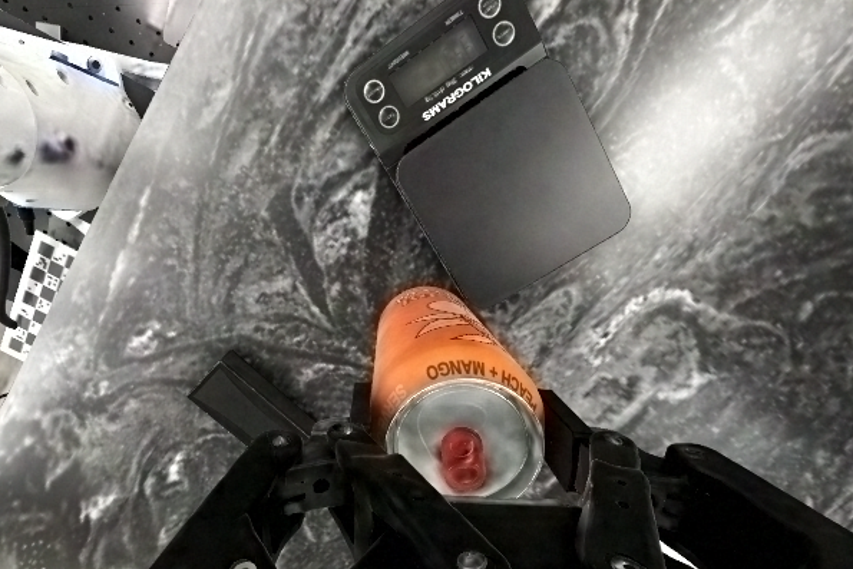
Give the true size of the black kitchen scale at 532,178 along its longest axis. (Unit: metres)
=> Approximately 0.194 m
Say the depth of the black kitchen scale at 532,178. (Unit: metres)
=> Approximately 0.277 m
